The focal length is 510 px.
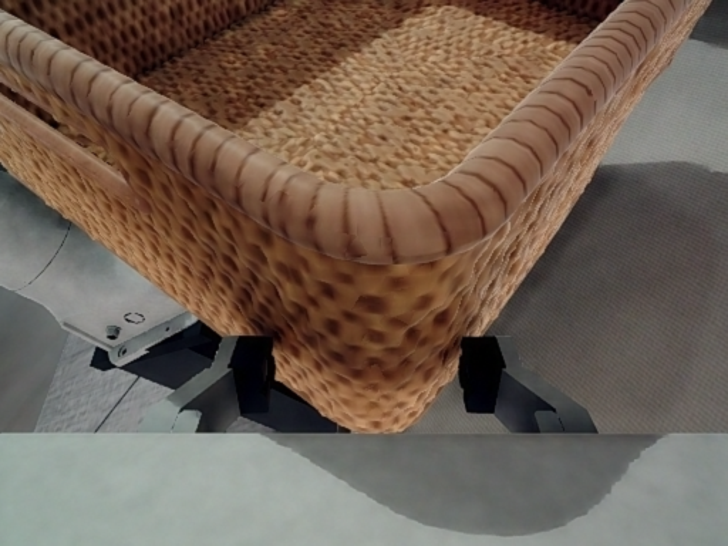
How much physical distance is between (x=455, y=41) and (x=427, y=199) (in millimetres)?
304

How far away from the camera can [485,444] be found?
11.0 centimetres

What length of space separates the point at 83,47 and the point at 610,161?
0.375 meters

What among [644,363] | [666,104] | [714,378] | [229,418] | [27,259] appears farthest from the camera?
[27,259]

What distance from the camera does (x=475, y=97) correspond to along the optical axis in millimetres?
308

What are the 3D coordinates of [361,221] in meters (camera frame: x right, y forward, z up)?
(0.000, 0.085, 0.009)

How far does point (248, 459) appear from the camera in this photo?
10.6 centimetres

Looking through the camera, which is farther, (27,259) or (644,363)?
(27,259)

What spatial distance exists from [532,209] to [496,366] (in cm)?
4.5

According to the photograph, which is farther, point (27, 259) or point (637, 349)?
point (27, 259)

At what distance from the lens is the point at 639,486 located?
100 mm

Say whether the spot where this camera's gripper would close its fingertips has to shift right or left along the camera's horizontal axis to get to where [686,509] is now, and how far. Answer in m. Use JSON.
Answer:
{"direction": "right", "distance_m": 0.060}

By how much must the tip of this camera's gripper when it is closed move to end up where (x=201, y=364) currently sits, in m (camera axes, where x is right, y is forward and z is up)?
(-0.222, 0.531, -0.100)

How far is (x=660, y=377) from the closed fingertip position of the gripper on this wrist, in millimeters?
245

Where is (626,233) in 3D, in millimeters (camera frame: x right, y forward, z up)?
(191, 373, 28)

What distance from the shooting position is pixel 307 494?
0.326 feet

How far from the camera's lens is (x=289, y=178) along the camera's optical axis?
9.0cm

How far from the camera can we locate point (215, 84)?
1.053 ft

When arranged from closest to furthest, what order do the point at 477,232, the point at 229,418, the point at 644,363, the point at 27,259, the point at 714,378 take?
the point at 477,232
the point at 229,418
the point at 714,378
the point at 644,363
the point at 27,259

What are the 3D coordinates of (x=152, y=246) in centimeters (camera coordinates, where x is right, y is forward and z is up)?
(-7.5, 18.2, 0.9)

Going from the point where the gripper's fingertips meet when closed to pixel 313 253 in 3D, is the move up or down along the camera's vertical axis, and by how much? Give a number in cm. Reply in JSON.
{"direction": "up", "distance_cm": 2.8}

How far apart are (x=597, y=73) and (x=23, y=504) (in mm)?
145

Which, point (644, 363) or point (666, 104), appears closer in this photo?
point (644, 363)

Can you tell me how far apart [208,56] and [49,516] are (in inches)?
12.35

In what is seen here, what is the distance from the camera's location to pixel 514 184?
0.091 meters

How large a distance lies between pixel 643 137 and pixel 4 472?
438mm

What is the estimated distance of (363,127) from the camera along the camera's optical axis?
0.960 feet
